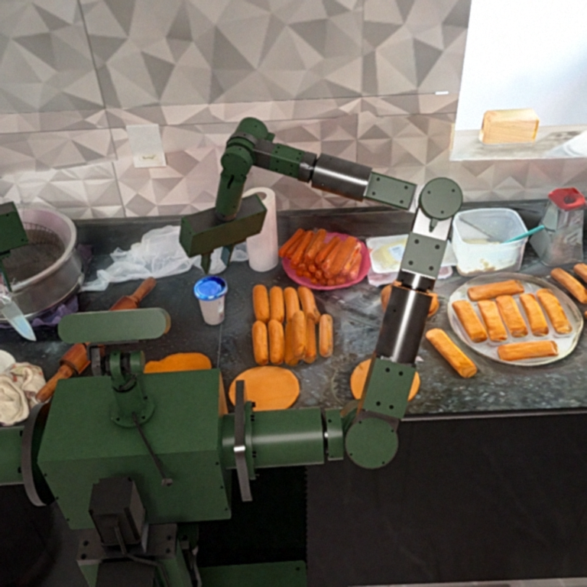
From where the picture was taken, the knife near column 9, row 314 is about one hundred twenty-seven centimetres away.
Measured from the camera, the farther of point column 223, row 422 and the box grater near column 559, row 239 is the box grater near column 559, row 239.
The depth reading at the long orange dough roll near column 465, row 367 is one hundred fifty centimetres.
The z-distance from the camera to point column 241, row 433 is one hundred nine centimetres.
